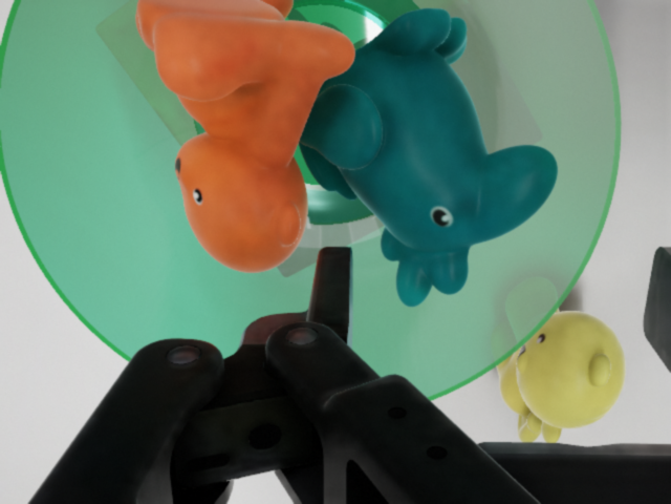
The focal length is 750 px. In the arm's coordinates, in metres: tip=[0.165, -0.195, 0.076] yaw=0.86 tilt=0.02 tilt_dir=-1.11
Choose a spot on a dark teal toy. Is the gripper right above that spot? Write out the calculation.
Dark teal toy: pixel (394, 131)
Going straight down, the gripper lands at: (471, 207)
Gap right in the image ~ -0.021 m
Gap up in the image ~ 0.020 m
Image right, in the arm's axes = (cos(yaw), sin(yaw)) = (cos(0.86), sin(0.86)) = (0.652, 0.758)
Image up, in the arm's axes = (-sin(yaw), cos(yaw)) = (-0.758, 0.652)
Move = gap right * image right + gap up * image up = -0.021 * (0.652, 0.758) + 0.020 * (-0.758, 0.652) = (-0.029, -0.003) m
Target = tip + move = (0.165, -0.195) + (-0.029, -0.003) = (0.136, -0.198) m
Length of the move = sqrt((-0.029)**2 + (-0.003)**2) = 0.029 m
Lined up (within 0.02 m)? 0.029 >= 0.02, so no
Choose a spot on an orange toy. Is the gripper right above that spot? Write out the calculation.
Orange toy: pixel (233, 187)
Going straight down, the gripper lands at: (471, 207)
Gap right in the image ~ -0.066 m
Gap up in the image ~ 0.006 m
Image right, in the arm's axes = (cos(yaw), sin(yaw)) = (cos(0.86), sin(0.86)) = (0.652, 0.758)
Image up, in the arm's axes = (-sin(yaw), cos(yaw)) = (-0.758, 0.652)
Move = gap right * image right + gap up * image up = -0.066 * (0.652, 0.758) + 0.006 * (-0.758, 0.652) = (-0.048, -0.046) m
Target = tip + move = (0.165, -0.195) + (-0.048, -0.046) = (0.117, -0.241) m
Length of the move = sqrt((-0.048)**2 + (-0.046)**2) = 0.066 m
Lined up (within 0.02 m)? 0.066 >= 0.02, so no
